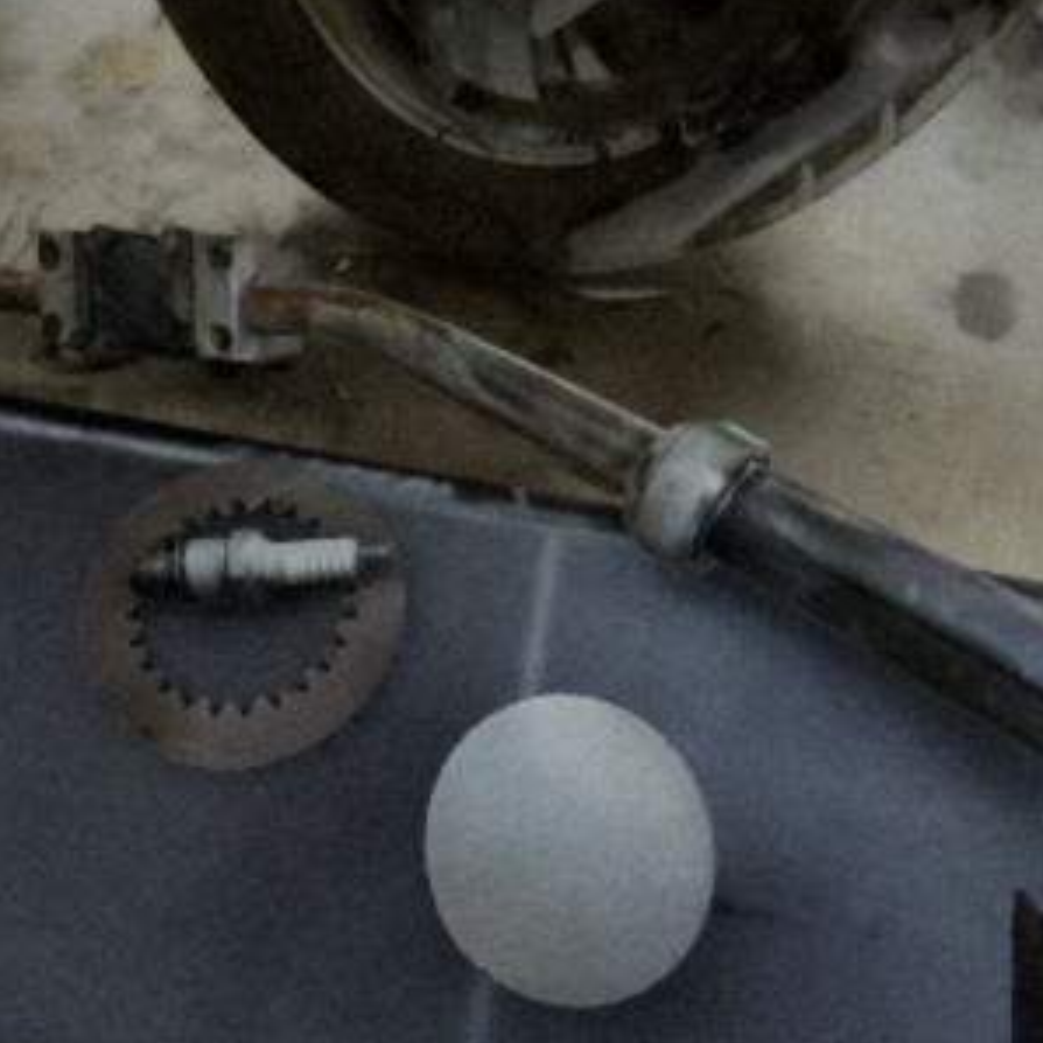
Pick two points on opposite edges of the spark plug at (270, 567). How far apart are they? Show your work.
Actual size ≈ 6.6 cm
Edge pixels: (133, 567), (364, 567)
Apparent size = 364 − 133 = 231 px
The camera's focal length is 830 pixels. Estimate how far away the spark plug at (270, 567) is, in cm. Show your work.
Depth = focal length × actual size ÷ apparent size = 830 × 6.6 ÷ 231 = 23.7 cm
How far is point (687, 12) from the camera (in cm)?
35.9
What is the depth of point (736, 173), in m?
0.419
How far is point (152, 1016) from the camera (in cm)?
20.3
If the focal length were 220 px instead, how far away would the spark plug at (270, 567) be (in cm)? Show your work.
Depth = focal length × actual size ÷ apparent size = 220 × 6.6 ÷ 231 = 6.3 cm
